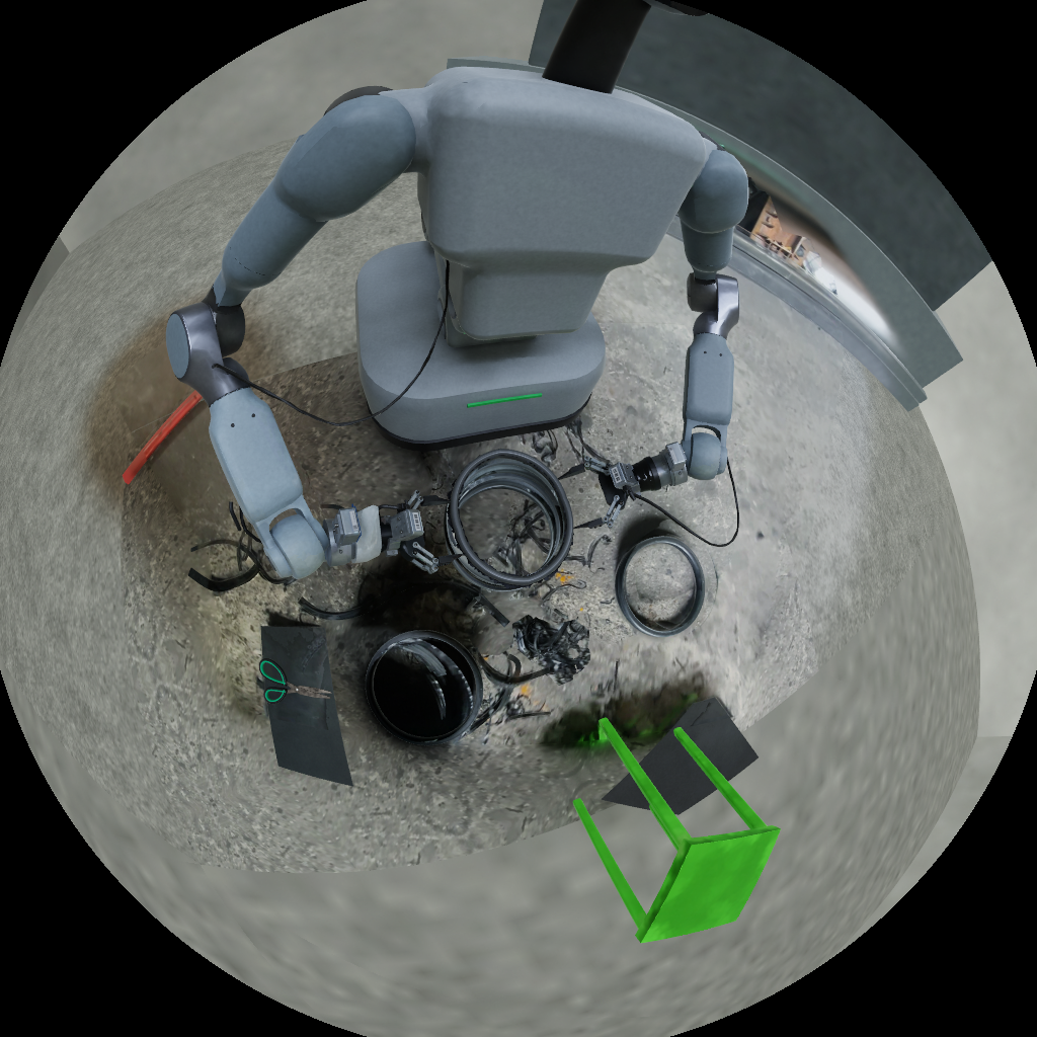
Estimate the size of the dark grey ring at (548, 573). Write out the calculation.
Real span ≈ 26.8 cm
Edge pixels: (484, 453), (536, 583)
Span in pixels = √((536 - 484)² + (583 - 453)²) = 140 px
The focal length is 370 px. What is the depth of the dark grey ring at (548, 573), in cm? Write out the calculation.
Distance from the camera = focal length · real span / span in pixels = 370 · 26.8 / 140 = 70.8 cm
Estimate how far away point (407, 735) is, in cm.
69.2
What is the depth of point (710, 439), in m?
0.629
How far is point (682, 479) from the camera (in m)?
0.658
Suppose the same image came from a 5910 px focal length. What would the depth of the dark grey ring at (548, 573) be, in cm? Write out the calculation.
Distance from the camera = focal length · real span / span in pixels = 5910 · 26.8 / 140 = 1131.3 cm
